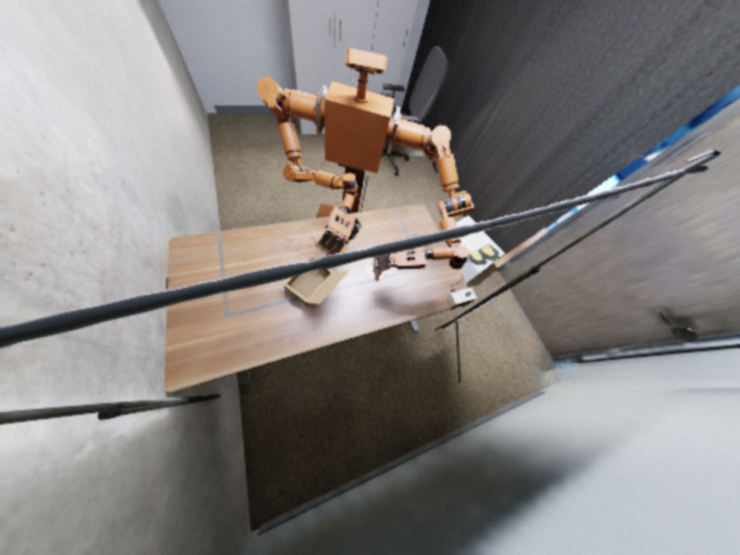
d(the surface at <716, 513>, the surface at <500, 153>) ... 93.5 inches
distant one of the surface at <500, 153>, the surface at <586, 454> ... The surface at <500, 153>
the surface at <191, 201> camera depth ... 62.6 inches
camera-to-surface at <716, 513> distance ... 23.2 inches
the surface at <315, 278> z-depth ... 45.5 inches
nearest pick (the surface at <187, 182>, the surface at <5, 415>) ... The surface at <5, 415>
